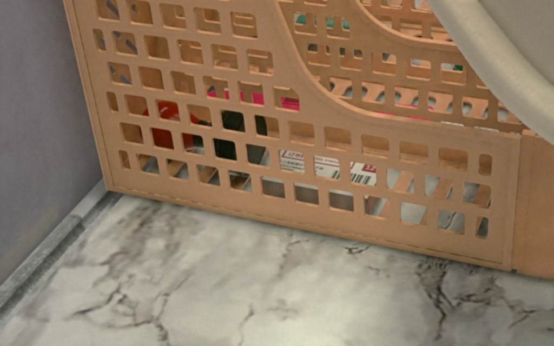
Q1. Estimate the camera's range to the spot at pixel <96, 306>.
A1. 54.6 cm

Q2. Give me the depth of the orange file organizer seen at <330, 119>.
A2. 52.7 cm

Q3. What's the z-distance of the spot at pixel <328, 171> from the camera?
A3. 59.4 cm

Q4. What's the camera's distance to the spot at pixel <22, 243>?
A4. 61.1 cm

